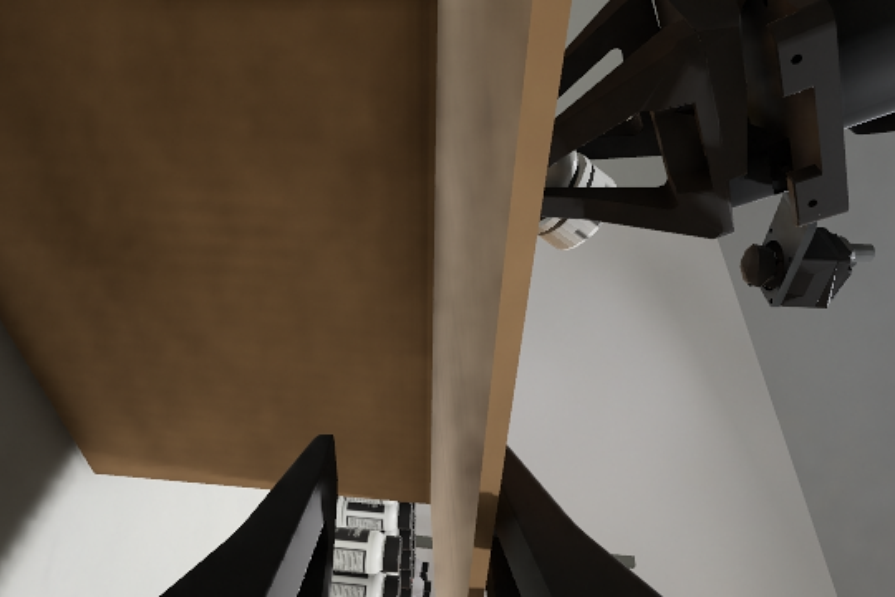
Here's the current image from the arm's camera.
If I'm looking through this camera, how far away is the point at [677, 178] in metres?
0.193
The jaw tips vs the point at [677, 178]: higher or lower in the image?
lower
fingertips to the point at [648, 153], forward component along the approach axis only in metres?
0.160
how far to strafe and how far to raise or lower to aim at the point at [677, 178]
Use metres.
right 0.087; up 0.019
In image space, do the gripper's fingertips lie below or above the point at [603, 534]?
above
